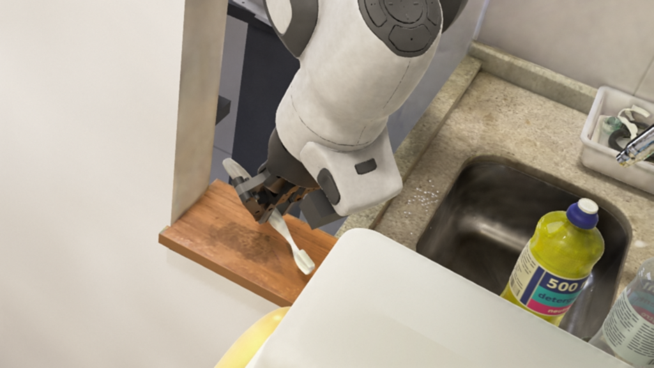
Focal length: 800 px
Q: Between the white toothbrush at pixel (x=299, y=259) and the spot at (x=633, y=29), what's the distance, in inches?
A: ~38.8 inches
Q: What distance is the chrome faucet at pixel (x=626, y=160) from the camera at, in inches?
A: Looks like 45.9 inches.
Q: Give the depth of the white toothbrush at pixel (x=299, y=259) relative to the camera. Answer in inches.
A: It's about 32.4 inches away.
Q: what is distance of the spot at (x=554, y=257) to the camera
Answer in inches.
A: Around 27.2 inches.
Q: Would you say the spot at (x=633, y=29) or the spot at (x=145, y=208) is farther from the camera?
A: The spot at (x=633, y=29), by depth.
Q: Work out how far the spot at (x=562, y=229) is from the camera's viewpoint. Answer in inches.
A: 27.3 inches or so.
